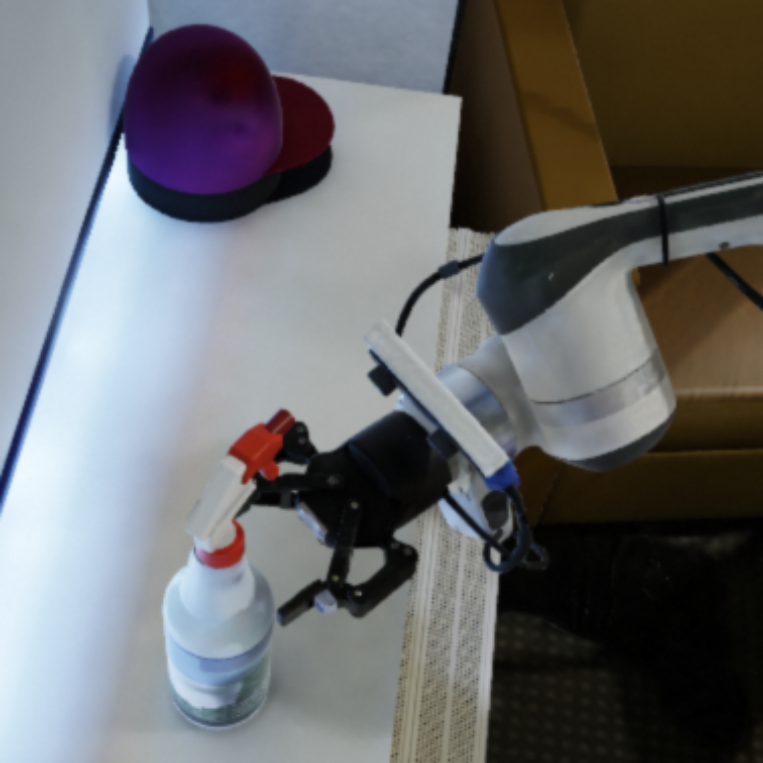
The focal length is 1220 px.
What is the width of the purple cap at (216,136)? A rough figure will do. Reply in plain English.
Edge to edge, the purple cap at (216,136) spans 7 inches.
how far away is the white spray bottle at (202,683) from the camera in this shot
A rough figure will do. Reply in plain English.
The camera is separated from the white spray bottle at (202,683) by 36 inches.
What's the straight distance from the white spray bottle at (202,683) over to the purple cap at (216,136)? A rough figure will do. Reply in plain English.
Straight-line distance, the white spray bottle at (202,683) to the purple cap at (216,136): 23 inches.
